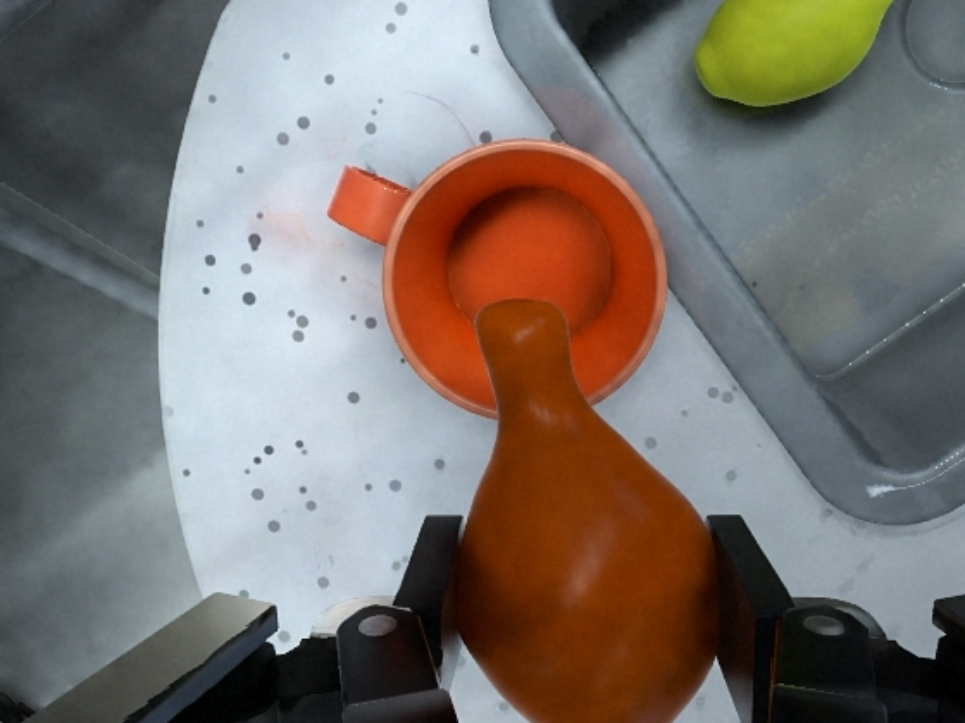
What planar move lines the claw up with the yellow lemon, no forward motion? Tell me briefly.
5.7 cm to the right and 11.2 cm up should do it.

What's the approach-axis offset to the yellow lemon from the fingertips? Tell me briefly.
9.7 cm more.

